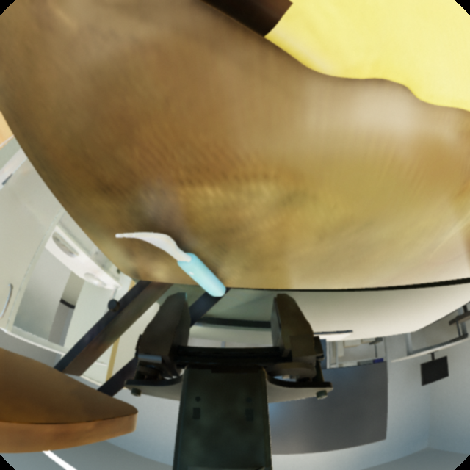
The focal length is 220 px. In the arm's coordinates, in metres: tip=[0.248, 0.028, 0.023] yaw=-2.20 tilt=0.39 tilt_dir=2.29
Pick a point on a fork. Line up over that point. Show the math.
Fork: at (211, 281)
Spot straight below the gripper: (232, 267)
Error right in the image: about -0.014 m
Error up in the image: about -0.006 m
Image right, in the arm's axes = (cos(yaw), sin(yaw)) = (cos(-2.20), sin(-2.20)) = (-0.589, -0.808)
Image up, in the arm's axes = (-sin(yaw), cos(yaw)) = (0.808, -0.589)
Move = error right * image right + error up * image up = -0.014 * (-0.589, -0.808) + (-0.006) * (0.808, -0.589) = (0.003, 0.015) m
New position = tip + move = (0.248, 0.028) + (0.003, 0.015) = (0.251, 0.043) m
Distance to move = sqrt(0.003^2 + 0.015^2) = 0.015 m
Lined up before the move (within 0.02 m)? 0.015 < 0.02, so yes
